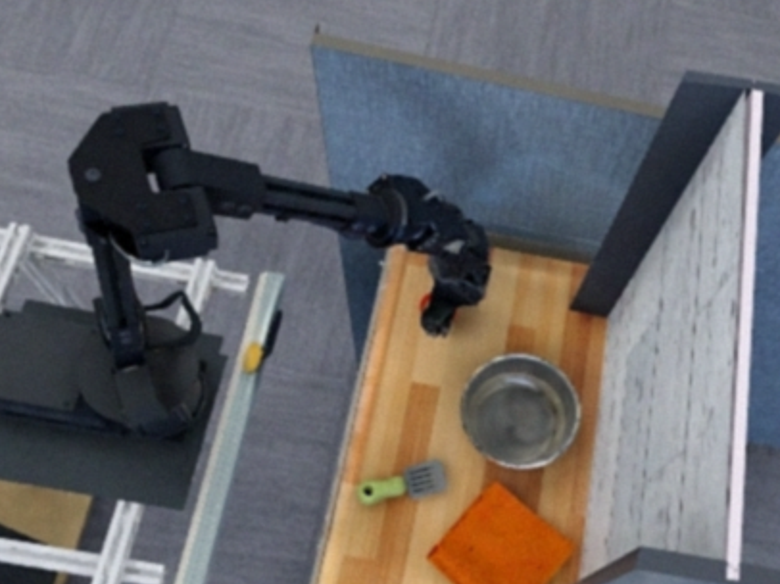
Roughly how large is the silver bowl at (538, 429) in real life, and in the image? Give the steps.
True span ≈ 12.0 cm
Edge pixels: (461, 411), (580, 411)
Span in pixels = 580 − 461 = 119 px
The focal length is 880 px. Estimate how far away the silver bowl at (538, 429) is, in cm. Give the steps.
Distance from the camera = focal length × true span / span in pixels = 880 × 12.0 / 119 = 88.7 cm
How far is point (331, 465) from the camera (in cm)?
148.3
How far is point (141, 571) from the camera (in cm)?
84.5
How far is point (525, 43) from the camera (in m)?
1.857
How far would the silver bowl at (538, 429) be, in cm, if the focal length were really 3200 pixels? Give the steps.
Distance from the camera = focal length × true span / span in pixels = 3200 × 12.0 / 119 = 322.7 cm
